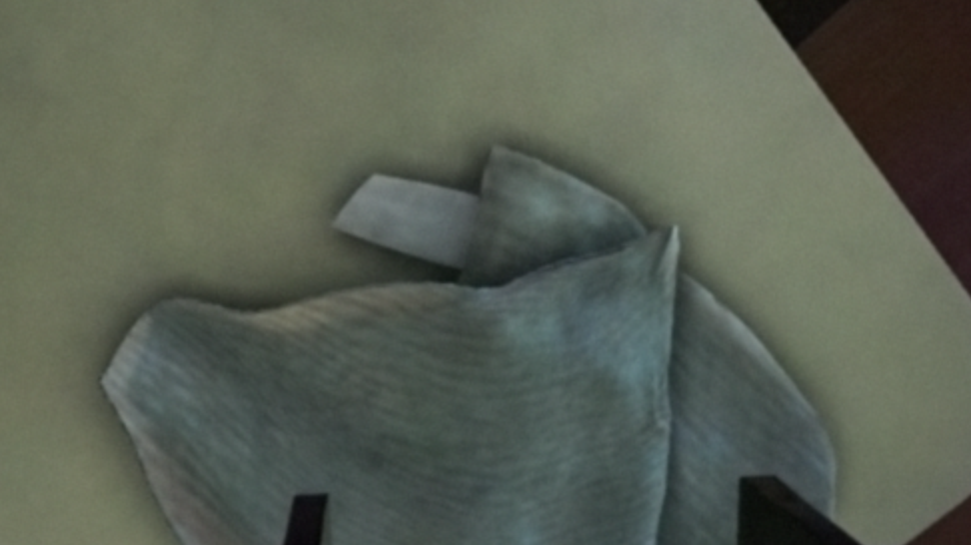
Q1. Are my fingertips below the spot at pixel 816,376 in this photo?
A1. Yes.

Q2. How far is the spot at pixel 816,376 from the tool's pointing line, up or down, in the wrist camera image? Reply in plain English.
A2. Move 1 millimetre up.

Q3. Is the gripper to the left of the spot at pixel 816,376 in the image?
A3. Yes

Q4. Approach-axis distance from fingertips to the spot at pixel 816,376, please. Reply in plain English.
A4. 97 millimetres.

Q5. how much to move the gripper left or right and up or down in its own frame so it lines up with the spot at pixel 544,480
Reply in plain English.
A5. Move the gripper 21 millimetres to the right and 25 millimetres down.

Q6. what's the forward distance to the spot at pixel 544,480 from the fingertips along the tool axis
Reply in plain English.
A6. Approximately 67 millimetres.

